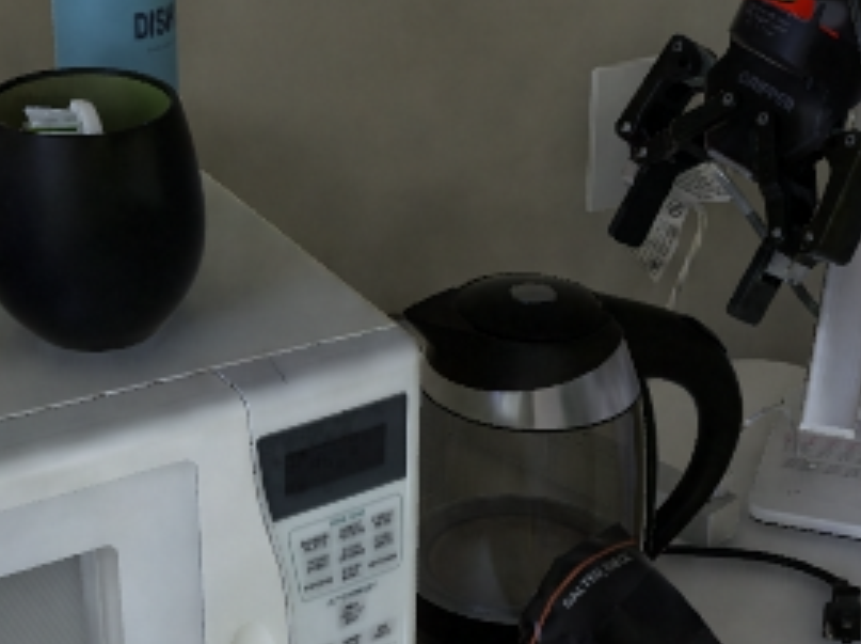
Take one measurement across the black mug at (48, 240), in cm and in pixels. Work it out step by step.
True span ≈ 12.6 cm
Edge pixels: (48, 71), (48, 342)
Apparent span = 342 - 71 = 271 px
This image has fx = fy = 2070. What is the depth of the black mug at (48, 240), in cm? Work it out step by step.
Distance = focal length × true span / apparent span = 2070 × 12.6 / 271 = 96.2 cm
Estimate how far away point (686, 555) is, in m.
1.417
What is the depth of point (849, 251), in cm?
96.2
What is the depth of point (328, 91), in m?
1.352
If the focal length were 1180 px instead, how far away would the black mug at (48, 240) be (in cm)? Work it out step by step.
Distance = focal length × true span / apparent span = 1180 × 12.6 / 271 = 54.9 cm
